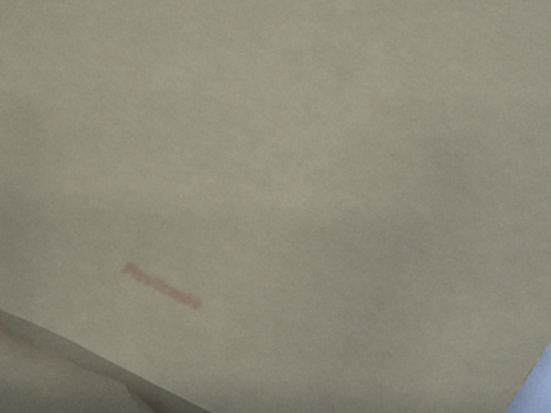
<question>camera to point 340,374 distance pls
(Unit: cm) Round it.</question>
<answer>Point 340,374 sits 13 cm from the camera.</answer>
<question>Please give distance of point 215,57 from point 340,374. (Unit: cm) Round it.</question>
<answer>Measured in 3D, the distance from point 215,57 to point 340,374 is 6 cm.</answer>
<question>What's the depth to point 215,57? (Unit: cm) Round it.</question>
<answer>Relative to the camera, point 215,57 sits at a depth of 15 cm.</answer>
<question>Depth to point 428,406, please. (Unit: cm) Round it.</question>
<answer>The image puts point 428,406 at a depth of 13 cm.</answer>
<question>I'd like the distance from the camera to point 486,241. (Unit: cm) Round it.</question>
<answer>Seen from the camera, point 486,241 lies at a depth of 14 cm.</answer>
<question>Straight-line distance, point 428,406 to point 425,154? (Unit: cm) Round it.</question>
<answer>Point 425,154 lies at a distance from point 428,406 of about 4 cm.</answer>
